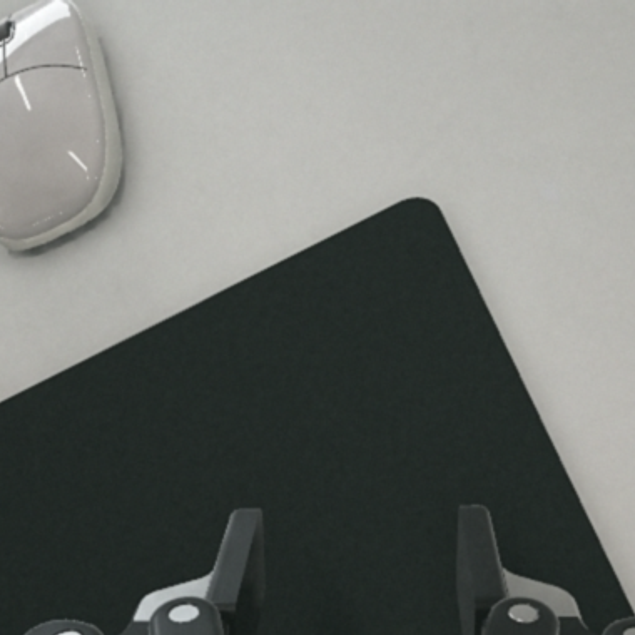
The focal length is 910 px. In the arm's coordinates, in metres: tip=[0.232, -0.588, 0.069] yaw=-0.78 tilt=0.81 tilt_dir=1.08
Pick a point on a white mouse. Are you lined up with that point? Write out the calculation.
White mouse: pixel (45, 74)
Spot straight below the gripper: (402, 568)
Error right in the picture ≈ -0.124 m
Error up in the picture ≈ 0.178 m
Picture right, in the arm's axes = (cos(yaw), sin(yaw)) = (cos(-0.78), sin(-0.78)) = (0.711, -0.703)
Picture up, in the arm's axes = (-sin(yaw), cos(yaw)) = (0.703, 0.711)
Move = error right · picture right + error up · picture up = -0.124 · (0.711, -0.703) + 0.178 · (0.703, 0.711) = (0.037, 0.214) m
Goal = tip + move = (0.232, -0.588) + (0.037, 0.214) = (0.269, -0.374) m
Distance to move = √(0.037² + 0.214²) = 0.217 m
Lined up (within 0.02 m)? 0.217 ≥ 0.02, so no
